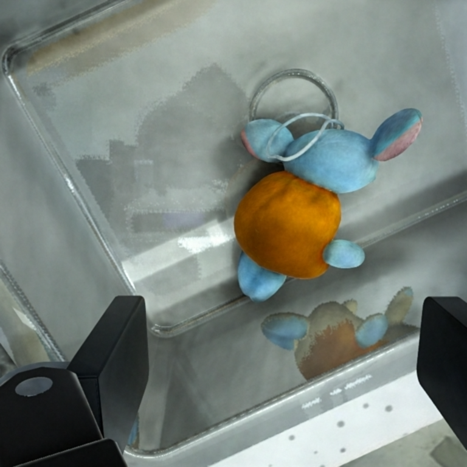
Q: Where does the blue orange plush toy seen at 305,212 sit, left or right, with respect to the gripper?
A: right
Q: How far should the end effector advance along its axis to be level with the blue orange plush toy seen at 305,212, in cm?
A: 6.6cm
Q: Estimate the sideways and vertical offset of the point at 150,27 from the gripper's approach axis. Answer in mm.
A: left: 46mm and up: 90mm
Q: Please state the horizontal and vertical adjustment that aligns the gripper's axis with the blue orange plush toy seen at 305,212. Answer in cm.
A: right: 1.6cm and up: 1.8cm
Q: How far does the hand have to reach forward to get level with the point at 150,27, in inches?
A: 3.8in
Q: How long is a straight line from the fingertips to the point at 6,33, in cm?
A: 15.0cm
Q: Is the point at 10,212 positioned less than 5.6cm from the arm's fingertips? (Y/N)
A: N
